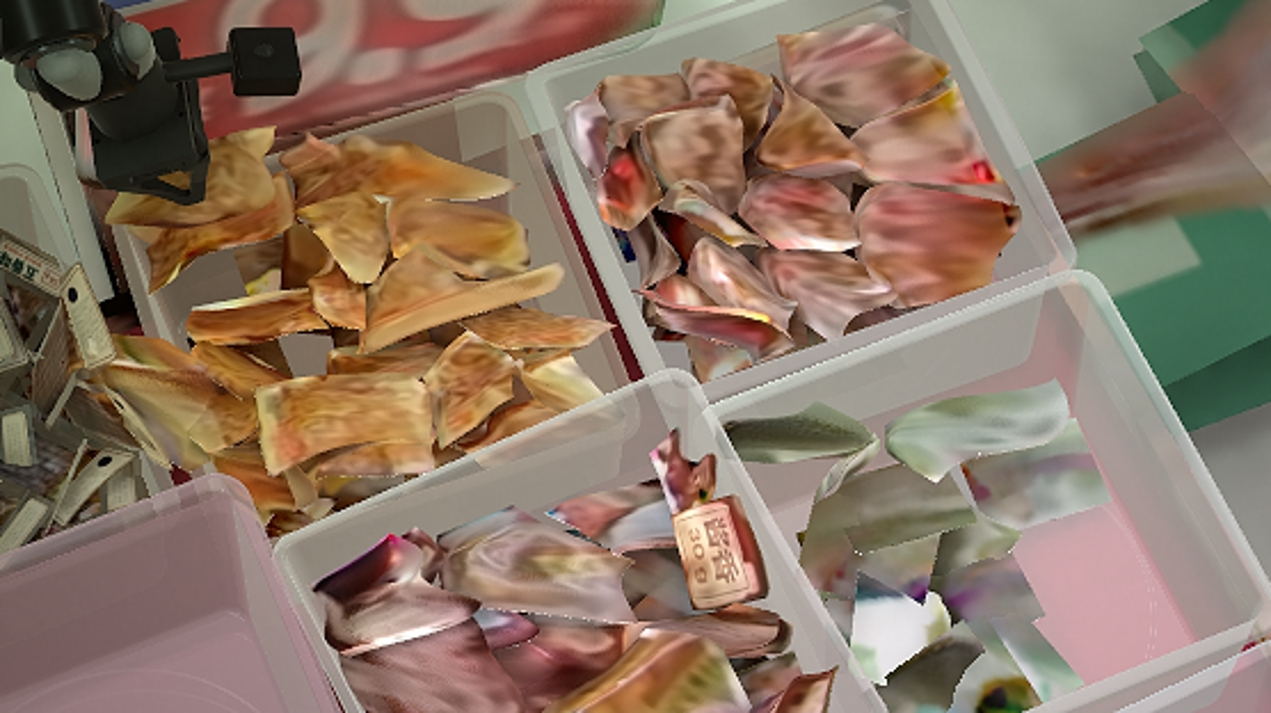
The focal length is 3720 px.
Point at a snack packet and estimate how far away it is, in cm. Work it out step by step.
Position in the image: (684, 193)
Opposite edges: (667, 189), (761, 236)
Span in the image = sqrt((761 - 667)^2 + (236 - 189)^2) = 105 px
Physical span: about 7.2 cm
Distance from the camera = focal length * physical span / span in the image = 3720 * 7.2 / 105 = 255.1 cm
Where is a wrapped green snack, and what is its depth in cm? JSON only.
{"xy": [997, 423], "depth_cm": 253.1}
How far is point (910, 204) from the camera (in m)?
2.568
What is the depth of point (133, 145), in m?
2.353
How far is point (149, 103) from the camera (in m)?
2.335
